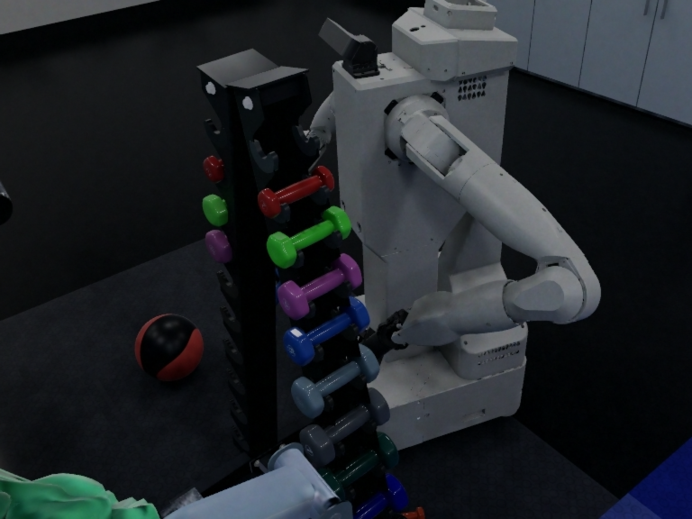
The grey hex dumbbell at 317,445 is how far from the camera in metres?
I'd say 1.40m.
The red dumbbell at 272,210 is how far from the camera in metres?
I'd say 1.20m.
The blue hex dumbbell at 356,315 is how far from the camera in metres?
I'd say 1.37m.
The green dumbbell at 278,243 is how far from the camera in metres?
I'd say 1.21m.
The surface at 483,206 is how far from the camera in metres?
I'd say 1.39m.
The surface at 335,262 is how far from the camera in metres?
I'd say 1.34m.
